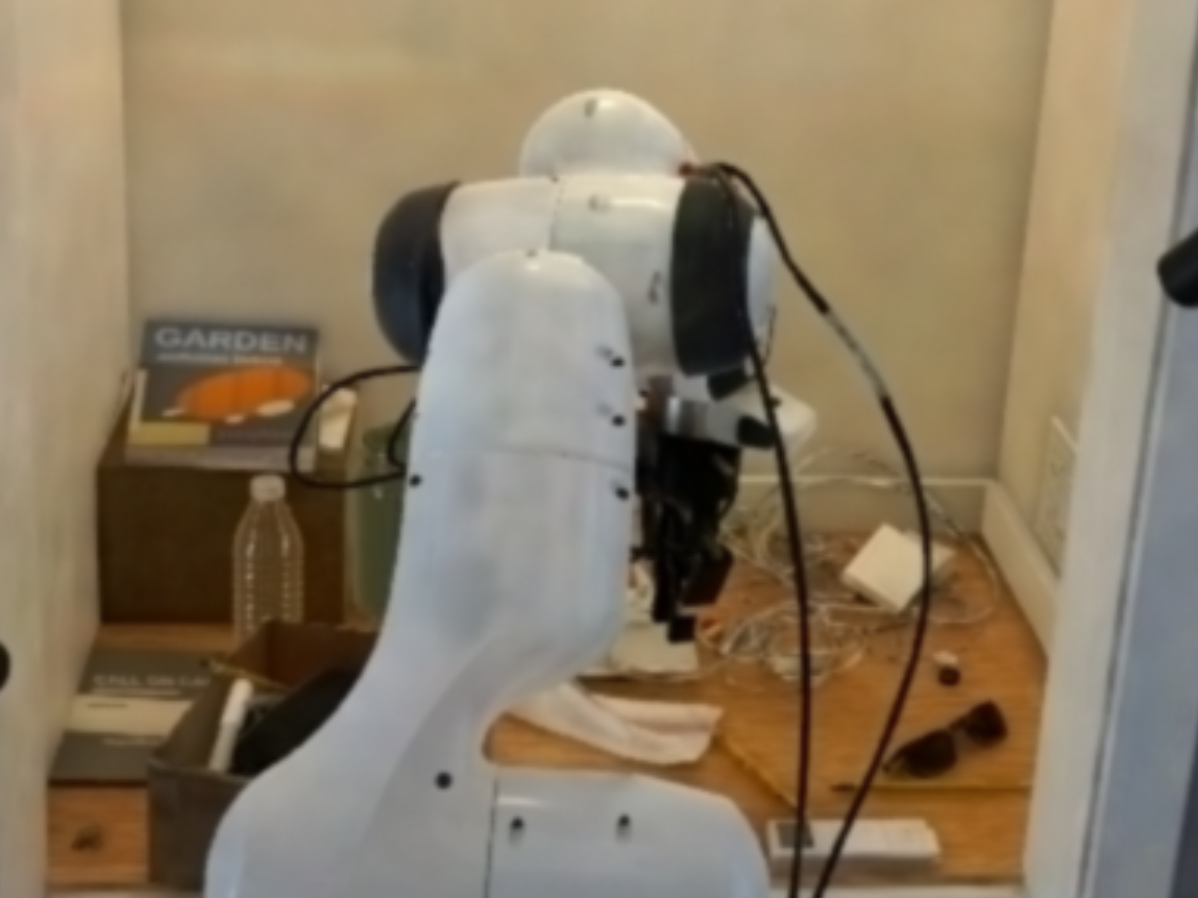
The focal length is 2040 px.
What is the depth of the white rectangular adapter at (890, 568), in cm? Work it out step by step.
True size ≈ 7.9 cm
Edge pixels: (862, 603), (913, 541)
Size in the image = √((913 - 862)² + (603 - 541)²) = 80 px
Depth = focal length · true size / size in the image = 2040 · 7.9 / 80 = 201.4 cm
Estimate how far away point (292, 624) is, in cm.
169.6
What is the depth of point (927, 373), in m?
2.13
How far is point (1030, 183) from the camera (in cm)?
207.4
